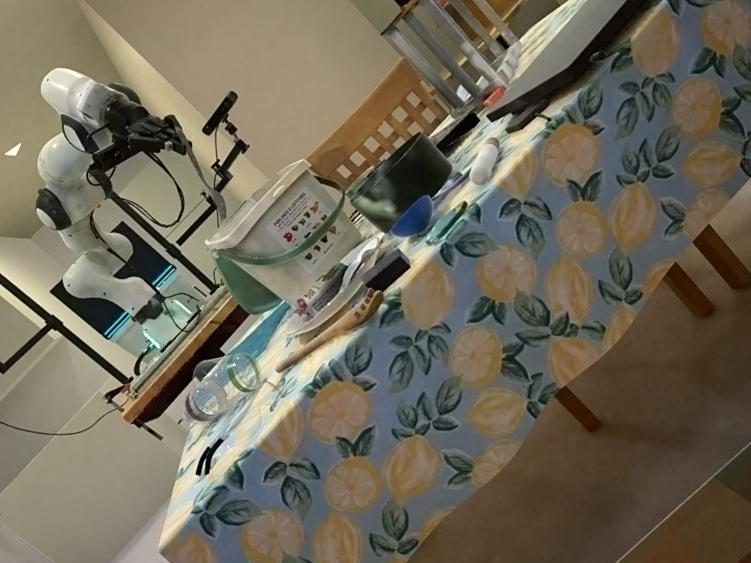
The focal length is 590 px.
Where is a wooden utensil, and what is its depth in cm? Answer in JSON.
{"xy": [366, 307], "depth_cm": 75.7}
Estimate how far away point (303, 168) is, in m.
1.22
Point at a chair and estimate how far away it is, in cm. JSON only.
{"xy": [379, 99], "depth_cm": 175.1}
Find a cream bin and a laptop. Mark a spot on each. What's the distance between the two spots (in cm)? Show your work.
Cream bin: at (259, 250), depth ≈ 114.8 cm
Laptop: at (578, 33), depth ≈ 87.0 cm
Gap in the image plane ≈ 58.7 cm
Depth gap = 114.8 − 87.0 = 27.8 cm
Distance = √(gap in the image plane² + depth gap²) = √(58.7² + 27.8²) = 65.0 cm
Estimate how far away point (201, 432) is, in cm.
107.1
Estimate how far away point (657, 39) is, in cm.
77.8
